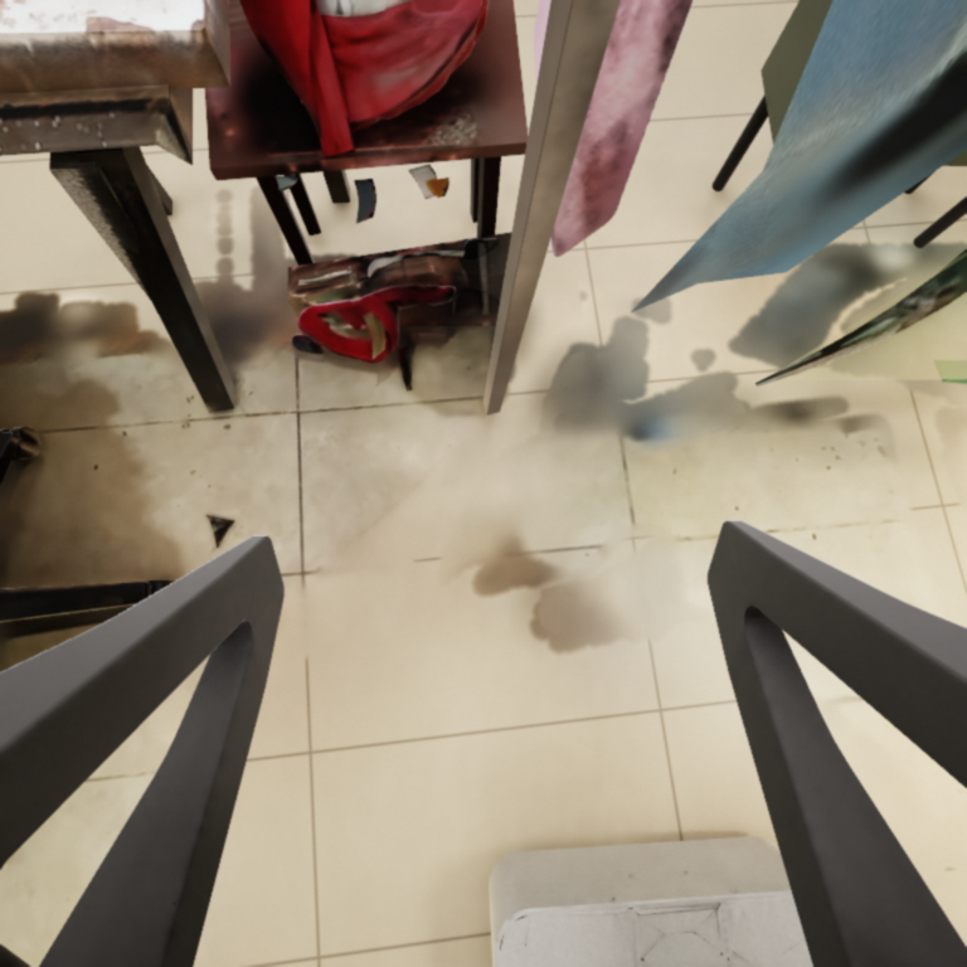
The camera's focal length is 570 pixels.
| point (953, 32) distance from viewpoint (cm) | 32 |
| gripper lateral delta to point (887, 112) (cm; count left as positive) | -26 |
| required lateral move for point (953, 32) | right |
| fingertip plane to point (887, 112) (cm) | 36 |
